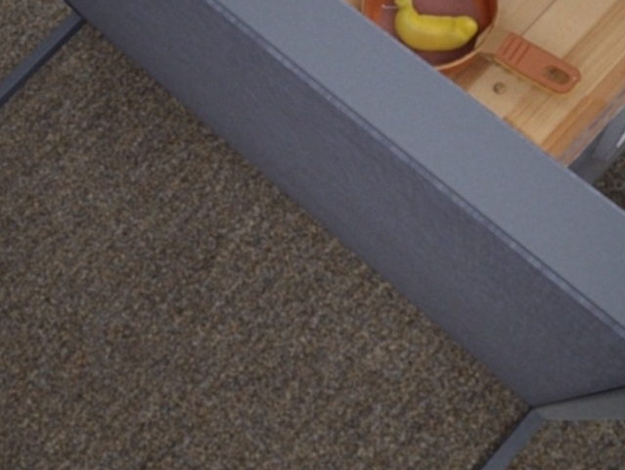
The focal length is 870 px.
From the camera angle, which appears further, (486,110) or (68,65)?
(68,65)

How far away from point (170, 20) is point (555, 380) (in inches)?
13.18

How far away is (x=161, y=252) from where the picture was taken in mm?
1143

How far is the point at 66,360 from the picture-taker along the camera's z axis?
44.28 inches

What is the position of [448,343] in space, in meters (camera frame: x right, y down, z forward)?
(0.165, 0.130, 1.063)

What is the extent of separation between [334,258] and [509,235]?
0.807 metres

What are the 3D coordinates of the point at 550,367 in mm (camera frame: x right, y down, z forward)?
(145, 80, 535)

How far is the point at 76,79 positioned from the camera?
4.022ft

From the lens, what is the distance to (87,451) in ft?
3.583

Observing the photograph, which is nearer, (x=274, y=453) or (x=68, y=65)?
(x=274, y=453)

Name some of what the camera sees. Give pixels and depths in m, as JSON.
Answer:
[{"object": "yellow banana", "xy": [417, 24], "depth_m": 0.568}]

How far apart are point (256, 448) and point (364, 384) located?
0.494 feet

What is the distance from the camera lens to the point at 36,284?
1157 mm

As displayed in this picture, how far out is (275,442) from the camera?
3.488 ft

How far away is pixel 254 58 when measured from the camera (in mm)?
378

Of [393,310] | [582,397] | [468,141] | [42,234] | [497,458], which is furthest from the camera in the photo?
[42,234]

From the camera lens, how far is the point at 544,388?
0.688m

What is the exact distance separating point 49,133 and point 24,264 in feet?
0.614
